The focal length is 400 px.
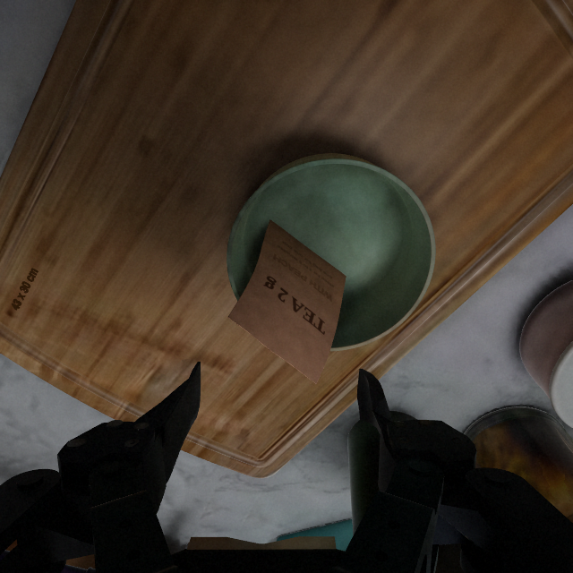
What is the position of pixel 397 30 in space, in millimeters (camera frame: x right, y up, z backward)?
(60, 137, -217)

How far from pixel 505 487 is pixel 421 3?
0.746 feet

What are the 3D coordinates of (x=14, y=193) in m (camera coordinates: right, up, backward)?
(-0.175, 0.060, -0.259)

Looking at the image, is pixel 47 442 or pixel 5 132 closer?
pixel 5 132

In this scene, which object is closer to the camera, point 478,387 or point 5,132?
point 5,132

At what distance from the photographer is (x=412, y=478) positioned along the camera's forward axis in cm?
10.4

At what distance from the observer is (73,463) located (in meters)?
0.109

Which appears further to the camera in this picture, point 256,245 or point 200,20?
point 256,245

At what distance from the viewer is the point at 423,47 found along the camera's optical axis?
0.220 m

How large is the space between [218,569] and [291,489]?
1.211 ft

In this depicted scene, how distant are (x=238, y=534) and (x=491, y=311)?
1.180 feet

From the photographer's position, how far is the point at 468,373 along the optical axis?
0.344m

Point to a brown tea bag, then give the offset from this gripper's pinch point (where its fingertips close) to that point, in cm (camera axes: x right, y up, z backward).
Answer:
(306,289), offset (1.5, 4.5, -5.1)

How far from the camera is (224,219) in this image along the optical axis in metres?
0.265

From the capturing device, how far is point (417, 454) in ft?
0.377

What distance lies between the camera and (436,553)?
10.4 centimetres

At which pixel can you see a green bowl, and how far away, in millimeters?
(372, 245), 267 millimeters

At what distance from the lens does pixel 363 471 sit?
0.318 m

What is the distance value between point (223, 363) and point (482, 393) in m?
0.226
